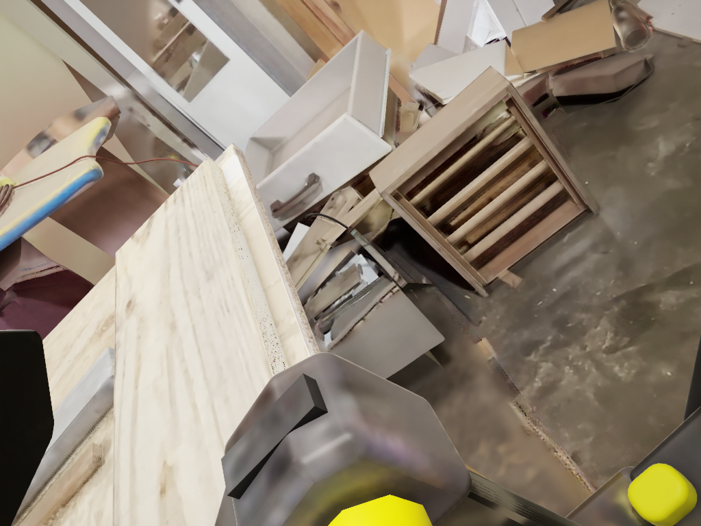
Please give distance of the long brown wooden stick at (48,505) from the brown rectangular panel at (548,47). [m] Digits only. 1.73
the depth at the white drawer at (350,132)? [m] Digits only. 1.41
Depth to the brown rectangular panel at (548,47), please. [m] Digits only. 1.78
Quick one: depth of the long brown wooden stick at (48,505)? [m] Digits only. 0.48
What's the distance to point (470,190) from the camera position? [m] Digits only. 1.41
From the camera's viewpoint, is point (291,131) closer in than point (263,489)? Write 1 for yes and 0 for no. 0
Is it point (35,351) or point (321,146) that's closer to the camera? point (35,351)
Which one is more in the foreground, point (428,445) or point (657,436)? point (428,445)
